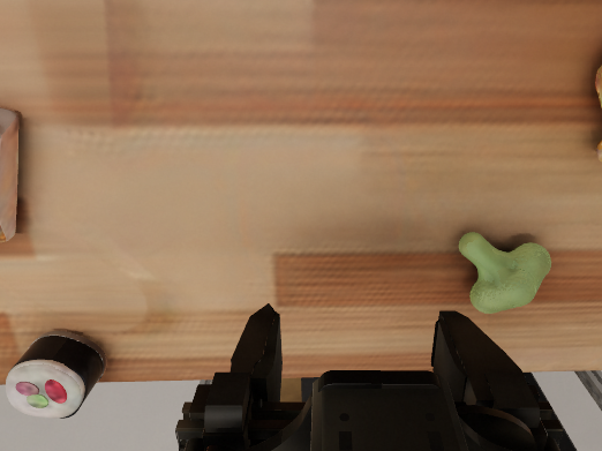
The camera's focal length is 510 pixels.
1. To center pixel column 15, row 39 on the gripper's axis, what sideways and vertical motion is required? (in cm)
It's 12.9cm to the left and 8.7cm up in the gripper's frame.
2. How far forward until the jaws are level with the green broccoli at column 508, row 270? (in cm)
That'd be 5.4cm.
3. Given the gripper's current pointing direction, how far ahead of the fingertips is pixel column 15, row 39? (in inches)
2.6in in the pointing direction.
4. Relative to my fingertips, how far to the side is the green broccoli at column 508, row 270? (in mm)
My estimate is 70mm to the right.
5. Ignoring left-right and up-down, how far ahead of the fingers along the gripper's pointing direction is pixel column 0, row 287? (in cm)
About 6.4cm, forward only.
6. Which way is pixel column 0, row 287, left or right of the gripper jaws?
Looks like left.
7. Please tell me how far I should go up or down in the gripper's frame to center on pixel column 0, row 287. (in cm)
The up/down move of the end effector in its own frame that lines it up with pixel column 0, row 287 is 2.3cm down.
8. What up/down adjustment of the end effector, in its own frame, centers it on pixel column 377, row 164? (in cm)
The gripper should go 3.6cm up.
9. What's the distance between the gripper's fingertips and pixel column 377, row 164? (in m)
The gap is 0.081m.
